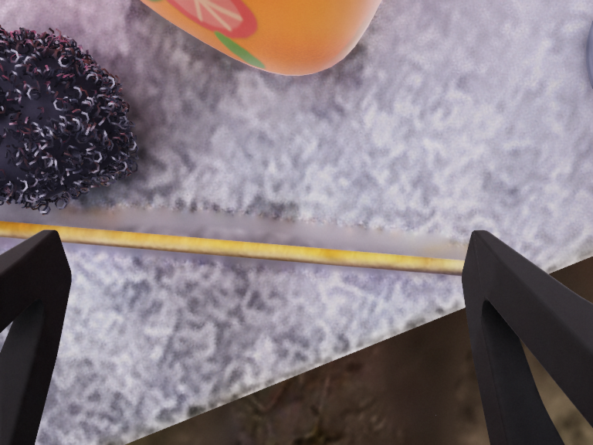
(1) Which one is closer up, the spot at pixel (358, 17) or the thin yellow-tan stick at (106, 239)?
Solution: The spot at pixel (358, 17).
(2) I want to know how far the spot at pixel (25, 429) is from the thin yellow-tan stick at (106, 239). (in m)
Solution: Roughly 0.114 meters.
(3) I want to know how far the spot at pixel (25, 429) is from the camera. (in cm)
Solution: Roughly 11.3 centimeters.
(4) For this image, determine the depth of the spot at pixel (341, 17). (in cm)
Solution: Roughly 17.3 centimeters.
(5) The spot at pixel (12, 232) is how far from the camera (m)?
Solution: Roughly 0.221 meters.
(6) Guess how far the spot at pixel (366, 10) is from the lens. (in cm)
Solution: Roughly 18.2 centimeters.
